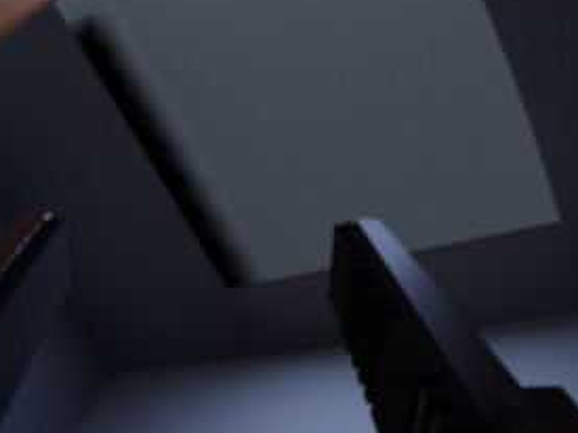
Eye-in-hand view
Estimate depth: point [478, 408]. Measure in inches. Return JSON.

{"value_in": 2.0}

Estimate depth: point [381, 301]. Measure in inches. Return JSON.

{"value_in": 2.8}

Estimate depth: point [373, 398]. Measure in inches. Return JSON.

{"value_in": 2.8}

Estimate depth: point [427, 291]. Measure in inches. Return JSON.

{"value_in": 2.9}

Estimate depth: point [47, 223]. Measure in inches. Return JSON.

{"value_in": 3.6}

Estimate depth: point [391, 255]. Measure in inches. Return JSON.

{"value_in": 3.4}

